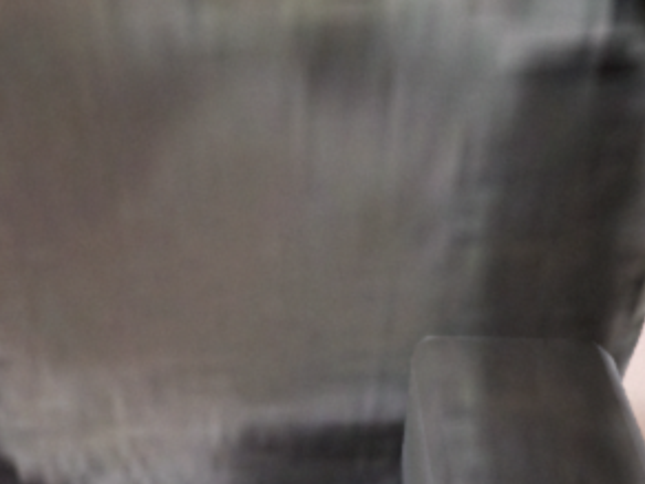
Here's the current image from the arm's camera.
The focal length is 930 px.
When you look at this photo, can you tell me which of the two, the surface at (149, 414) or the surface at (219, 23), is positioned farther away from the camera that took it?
The surface at (149, 414)
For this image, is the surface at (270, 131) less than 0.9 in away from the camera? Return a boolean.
False
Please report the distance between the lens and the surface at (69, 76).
Roughly 2.1 in
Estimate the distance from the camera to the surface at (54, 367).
Roughly 2.8 in
